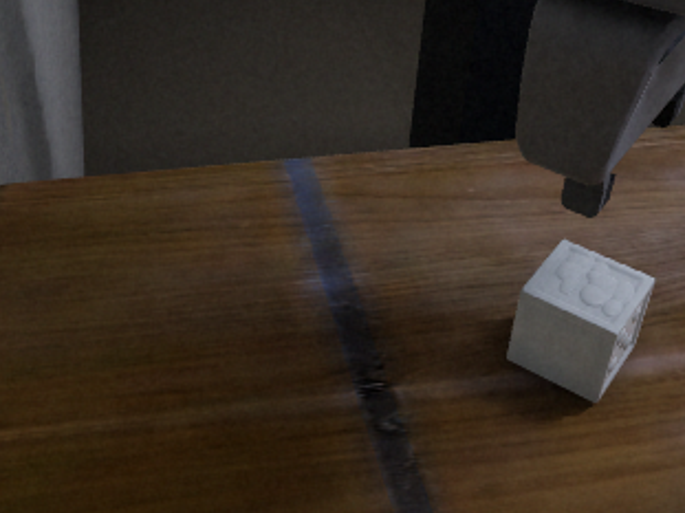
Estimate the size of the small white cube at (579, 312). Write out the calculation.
True size ≈ 7.4 cm
Edge pixels: (547, 378), (607, 258)
Size in the image = sqrt((607 - 547)^2 + (378 - 258)^2) = 134 px
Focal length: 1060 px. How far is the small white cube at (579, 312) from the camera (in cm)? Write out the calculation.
Depth = focal length * true size / size in the image = 1060 * 7.4 / 134 = 58.5 cm
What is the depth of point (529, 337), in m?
0.58
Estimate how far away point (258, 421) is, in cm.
55.9
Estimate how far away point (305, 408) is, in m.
0.57
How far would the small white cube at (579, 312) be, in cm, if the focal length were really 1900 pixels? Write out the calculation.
Depth = focal length * true size / size in the image = 1900 * 7.4 / 134 = 104.9 cm
